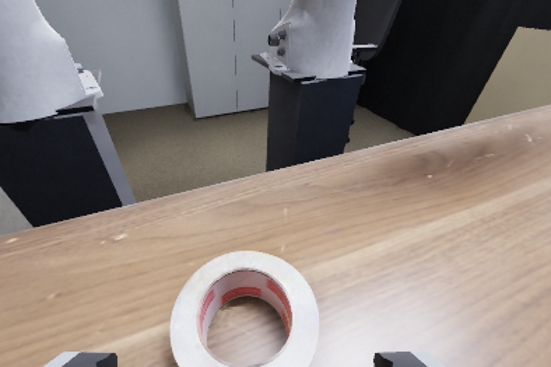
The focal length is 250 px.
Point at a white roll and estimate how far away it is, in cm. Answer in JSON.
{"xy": [287, 289], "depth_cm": 12.4}
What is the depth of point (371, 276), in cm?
16.0
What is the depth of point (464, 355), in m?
0.127
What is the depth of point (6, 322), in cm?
13.9
